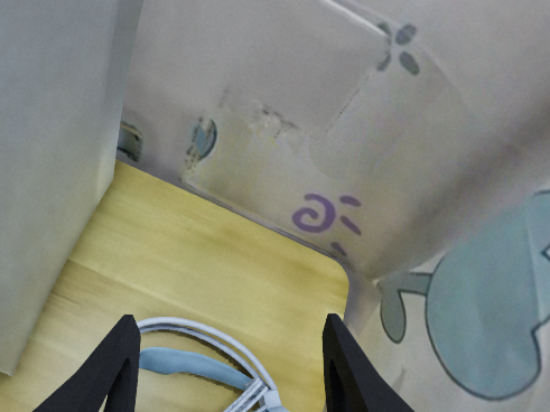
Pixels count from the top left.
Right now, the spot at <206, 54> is 25 cm from the gripper tips.
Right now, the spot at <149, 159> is 36 cm from the gripper tips.
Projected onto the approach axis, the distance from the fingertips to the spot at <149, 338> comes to 11 cm.
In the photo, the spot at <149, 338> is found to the left of the gripper.
